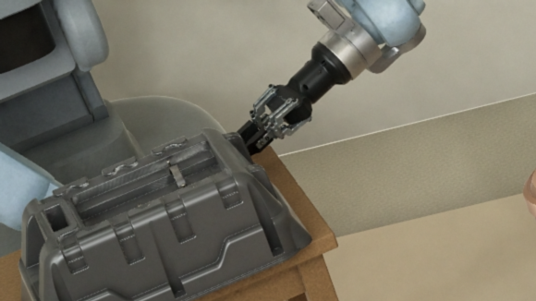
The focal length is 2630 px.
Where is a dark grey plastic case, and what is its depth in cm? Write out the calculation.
Position in the image: (161, 255)
Edge pixels: (21, 288), (271, 182)
Size in pixels = √((271 - 21)² + (288 - 182)²) = 272 px
Physical size ≈ 36.0 cm
Distance = focal length × physical size / size in pixels = 2630 × 36.0 / 272 = 348.1 cm
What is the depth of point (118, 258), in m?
3.38
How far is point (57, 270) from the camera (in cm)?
336.1
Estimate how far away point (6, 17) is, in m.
4.01
